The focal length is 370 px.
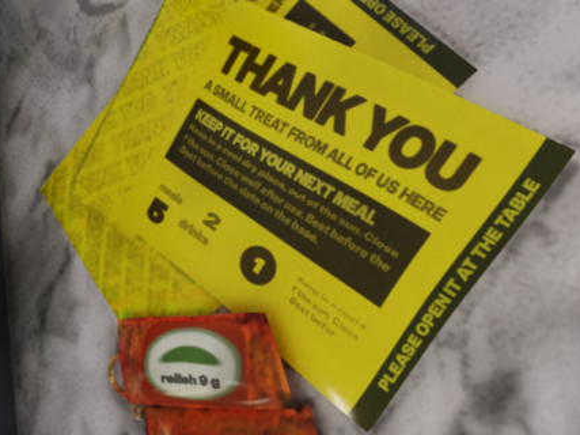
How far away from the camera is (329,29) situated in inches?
5.04

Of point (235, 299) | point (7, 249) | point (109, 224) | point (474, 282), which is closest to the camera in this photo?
point (474, 282)

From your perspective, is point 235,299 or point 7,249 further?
point 7,249

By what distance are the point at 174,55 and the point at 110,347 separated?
0.121 metres

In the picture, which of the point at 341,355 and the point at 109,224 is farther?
the point at 109,224

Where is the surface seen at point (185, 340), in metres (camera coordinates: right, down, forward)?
(-0.037, 0.043, 0.129)

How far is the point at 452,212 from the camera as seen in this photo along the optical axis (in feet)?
0.366

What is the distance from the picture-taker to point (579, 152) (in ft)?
0.344

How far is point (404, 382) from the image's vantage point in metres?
0.114

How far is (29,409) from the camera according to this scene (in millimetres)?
161

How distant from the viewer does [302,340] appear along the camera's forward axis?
0.122 m

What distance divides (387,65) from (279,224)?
6.2 cm

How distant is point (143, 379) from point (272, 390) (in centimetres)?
4.9

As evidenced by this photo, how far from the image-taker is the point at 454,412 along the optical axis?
0.109m

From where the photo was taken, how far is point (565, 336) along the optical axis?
0.102 m

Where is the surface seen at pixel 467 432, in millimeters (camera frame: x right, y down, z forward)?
(50, 60, 108)

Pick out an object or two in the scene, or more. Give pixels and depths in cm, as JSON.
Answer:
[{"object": "red sauce packet", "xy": [226, 345], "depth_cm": 12.3}, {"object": "yellow package", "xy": [326, 250], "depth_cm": 12.2}, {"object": "flat yellow rectangle", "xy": [127, 290], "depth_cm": 14.7}]

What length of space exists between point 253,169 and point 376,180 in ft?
0.139
